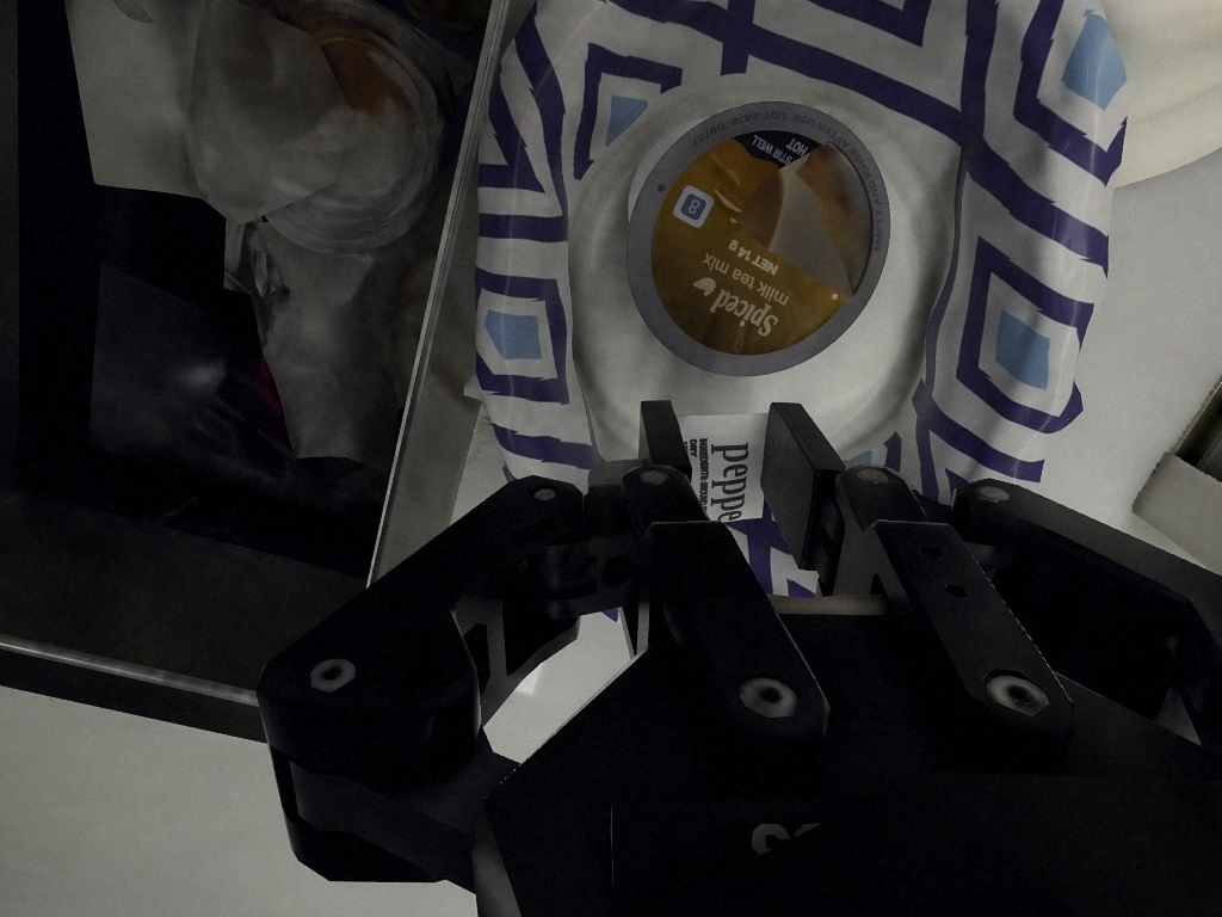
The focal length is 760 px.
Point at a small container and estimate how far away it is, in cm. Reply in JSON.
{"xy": [773, 211], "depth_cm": 18.0}
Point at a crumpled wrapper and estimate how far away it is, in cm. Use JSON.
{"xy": [254, 282], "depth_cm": 38.8}
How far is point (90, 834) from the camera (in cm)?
27.0
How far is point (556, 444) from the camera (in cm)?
17.0
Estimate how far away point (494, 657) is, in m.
0.11
